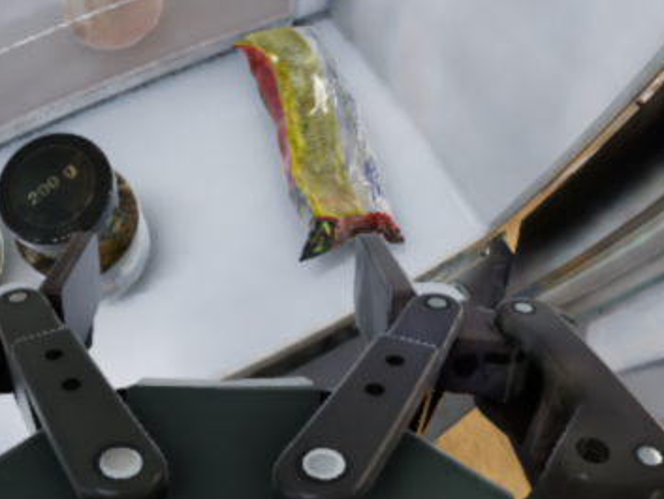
Question: Who is nearer to the camera, point column 209, row 89 or point column 523, row 172?
Answer: point column 523, row 172

Question: Along the optical axis, what's the offset from point column 0, row 262 to point column 192, row 117?
Answer: 0.066 meters

Question: Work out how far the snack pack at pixel column 300, row 113 is from point column 523, row 172.
Answer: 0.137 meters

